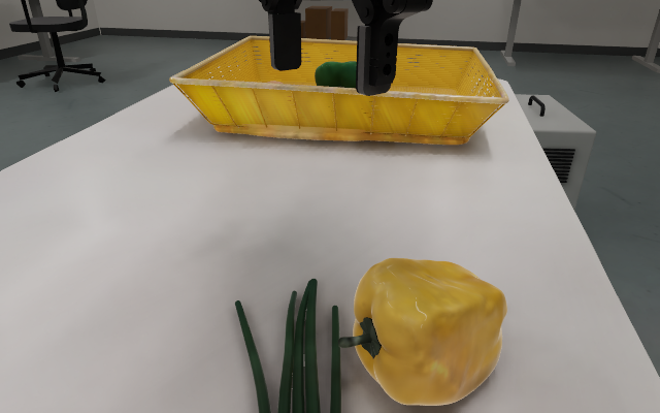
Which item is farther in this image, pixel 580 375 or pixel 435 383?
pixel 580 375

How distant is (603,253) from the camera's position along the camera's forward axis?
173.6 cm

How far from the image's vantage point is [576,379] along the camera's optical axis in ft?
0.896

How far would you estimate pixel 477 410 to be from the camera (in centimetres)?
25.4

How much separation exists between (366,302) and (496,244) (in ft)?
0.633

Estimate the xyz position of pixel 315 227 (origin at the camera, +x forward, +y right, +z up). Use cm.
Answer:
(42.1, -1.3, -1.9)

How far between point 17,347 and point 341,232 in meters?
0.244

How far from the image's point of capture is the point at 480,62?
2.401ft

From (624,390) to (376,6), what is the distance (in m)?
0.250

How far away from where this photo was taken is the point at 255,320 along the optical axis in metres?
0.315

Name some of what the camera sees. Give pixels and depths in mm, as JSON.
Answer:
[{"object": "green onion", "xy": [295, 353], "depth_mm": 273}, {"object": "yellow basket", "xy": [422, 108], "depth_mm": 558}, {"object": "yellow bell pepper", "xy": [423, 308], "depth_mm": 225}]

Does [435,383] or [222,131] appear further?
[222,131]

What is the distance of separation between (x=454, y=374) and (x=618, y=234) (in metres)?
1.927

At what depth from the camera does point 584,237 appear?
40.8cm

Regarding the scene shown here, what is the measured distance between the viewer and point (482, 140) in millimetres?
616

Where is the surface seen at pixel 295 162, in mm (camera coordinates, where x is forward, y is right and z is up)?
(551, -40, 51)

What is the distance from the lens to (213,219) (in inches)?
17.07

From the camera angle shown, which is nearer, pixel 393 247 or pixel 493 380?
pixel 493 380
